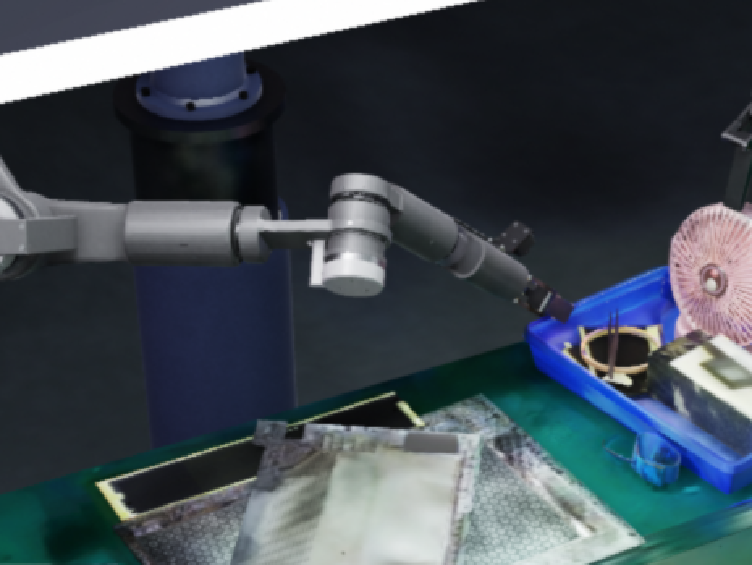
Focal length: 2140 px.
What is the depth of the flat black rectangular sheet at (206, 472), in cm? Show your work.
True span ≈ 15.8 cm
Endpoints: (108, 502), (261, 456)
Span in pixels = √((261 - 108)² + (502 - 456)²) = 160 px
Distance = focal length × true span / span in pixels = 2140 × 15.8 / 160 = 211.3 cm
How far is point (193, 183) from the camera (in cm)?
230.8
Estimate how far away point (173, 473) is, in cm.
208.3
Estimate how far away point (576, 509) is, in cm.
205.6
